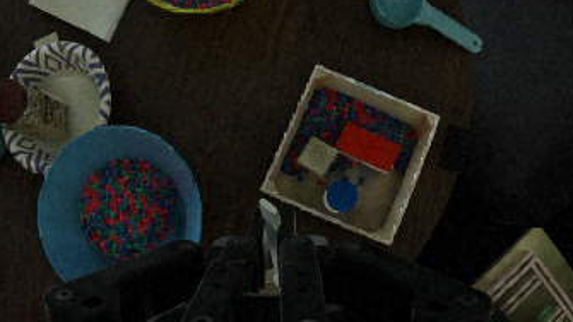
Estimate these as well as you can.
the toy letter block near [315, 151] lateral offset relative to the gripper (m; count right as positive):
0.027
fingertips to the jar near [52, 119] (m; use signs: + is right and up and forward):
[-0.254, 0.000, 0.260]
forward gap from fingertips along the gripper's axis to the blue bowl near [55, 209] (m):
0.223
camera range to the toy letter block near [315, 151] (m):
0.459
the blue bowl near [55, 209] side-to-side offset relative to the gripper (m; count right as positive):
-0.240
